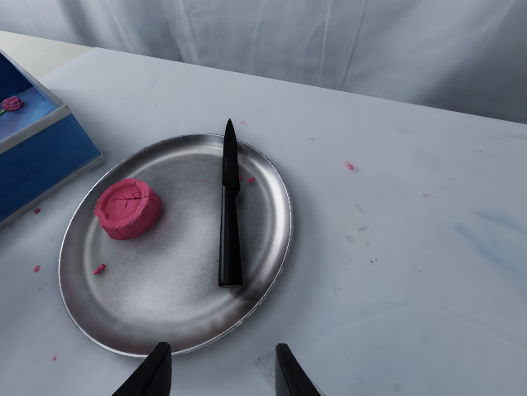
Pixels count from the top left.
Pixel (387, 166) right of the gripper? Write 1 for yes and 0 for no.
1
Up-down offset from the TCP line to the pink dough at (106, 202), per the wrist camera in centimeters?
5.3 up
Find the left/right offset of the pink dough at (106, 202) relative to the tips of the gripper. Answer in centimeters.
14.6 left
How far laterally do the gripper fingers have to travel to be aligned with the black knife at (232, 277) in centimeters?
0.4 right
